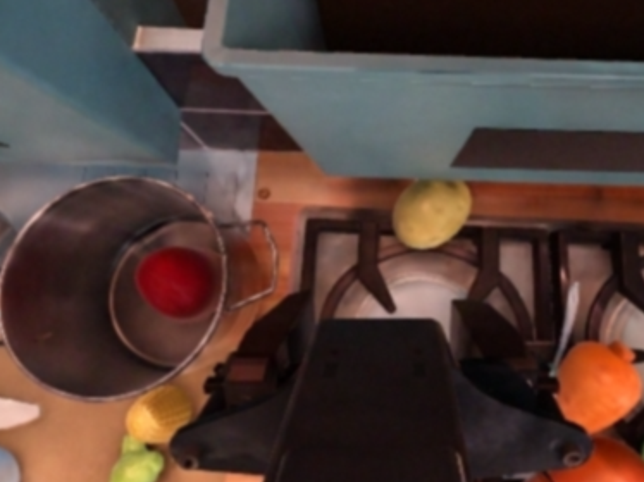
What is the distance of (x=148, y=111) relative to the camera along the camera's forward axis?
0.19 meters

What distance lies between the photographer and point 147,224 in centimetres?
25.7

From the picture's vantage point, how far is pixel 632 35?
0.11m

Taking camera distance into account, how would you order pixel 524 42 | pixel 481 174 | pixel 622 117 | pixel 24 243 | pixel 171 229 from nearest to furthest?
pixel 622 117, pixel 524 42, pixel 481 174, pixel 24 243, pixel 171 229

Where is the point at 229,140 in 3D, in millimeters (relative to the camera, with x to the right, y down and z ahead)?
(-49, -59, 250)

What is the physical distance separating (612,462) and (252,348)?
0.15 metres

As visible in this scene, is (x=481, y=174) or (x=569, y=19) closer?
(x=569, y=19)

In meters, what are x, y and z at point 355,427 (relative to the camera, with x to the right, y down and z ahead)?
(0.006, 0.028, 0.062)

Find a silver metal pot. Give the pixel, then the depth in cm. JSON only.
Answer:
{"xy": [88, 302], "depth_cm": 24.5}

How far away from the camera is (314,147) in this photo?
0.505ft

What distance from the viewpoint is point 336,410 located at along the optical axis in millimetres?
66

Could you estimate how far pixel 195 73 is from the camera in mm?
186

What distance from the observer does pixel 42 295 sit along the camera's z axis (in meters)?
0.22

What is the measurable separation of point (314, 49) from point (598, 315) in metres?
0.19

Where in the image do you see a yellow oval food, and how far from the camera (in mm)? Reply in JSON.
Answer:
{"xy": [438, 217], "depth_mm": 186}

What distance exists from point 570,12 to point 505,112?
1.54 inches

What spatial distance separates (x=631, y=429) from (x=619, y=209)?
0.408ft

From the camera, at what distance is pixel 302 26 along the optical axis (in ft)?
0.46

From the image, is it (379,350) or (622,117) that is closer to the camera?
(379,350)

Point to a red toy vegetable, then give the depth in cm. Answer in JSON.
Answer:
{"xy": [186, 286], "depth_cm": 21.2}
